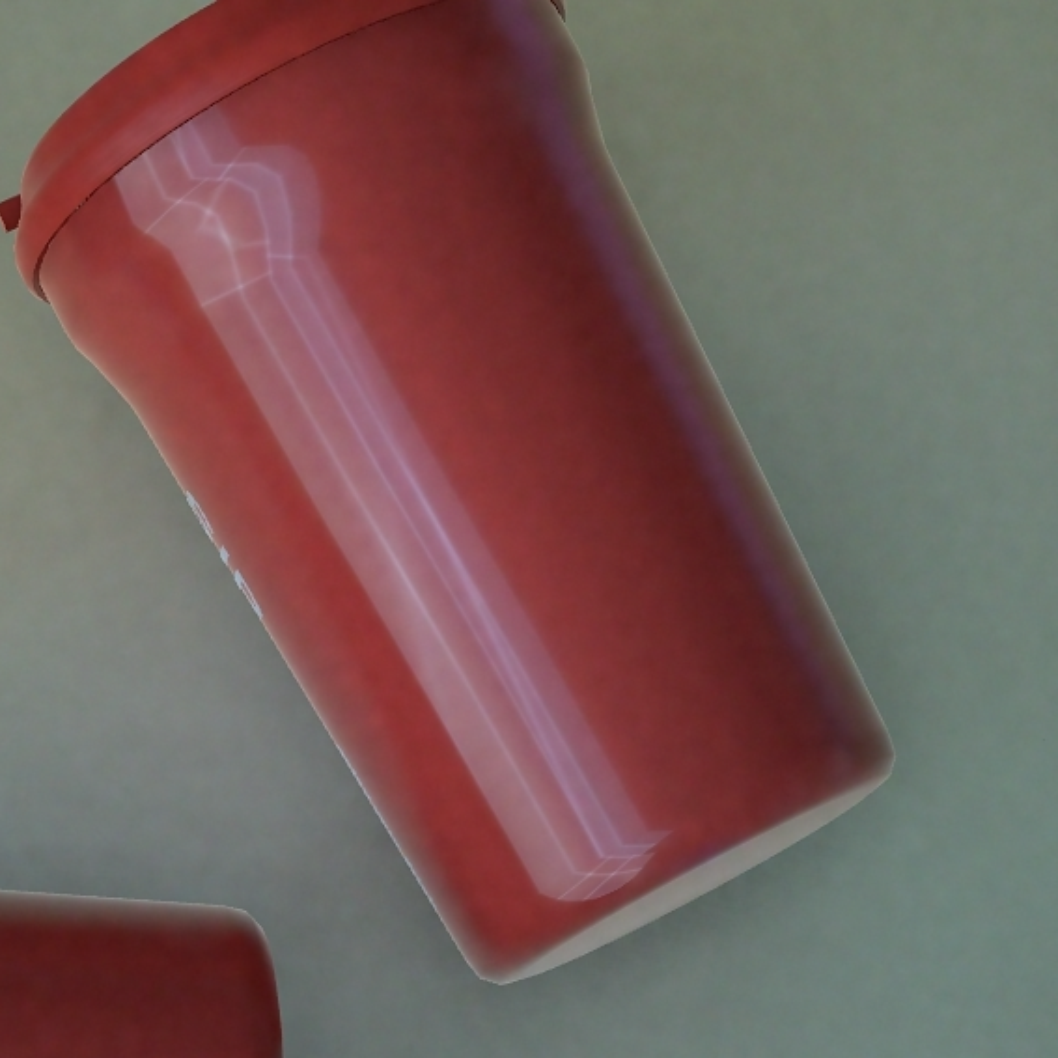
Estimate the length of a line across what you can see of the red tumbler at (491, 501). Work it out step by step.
Physical span: about 12.5 cm
Edges: (260, 78), (705, 893)
Span in pixels = sqrt((705 - 260)^2 + (893 - 78)^2) = 929 px
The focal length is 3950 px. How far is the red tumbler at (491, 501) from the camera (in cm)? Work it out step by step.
Distance from the camera = focal length * physical span / span in pixels = 3950 * 12.5 / 929 = 53.1 cm
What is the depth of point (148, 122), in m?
0.537
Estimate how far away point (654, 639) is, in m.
0.527
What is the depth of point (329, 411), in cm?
53.4
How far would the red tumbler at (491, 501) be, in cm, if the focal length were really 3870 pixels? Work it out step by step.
Distance from the camera = focal length * physical span / span in pixels = 3870 * 12.5 / 929 = 52.1 cm
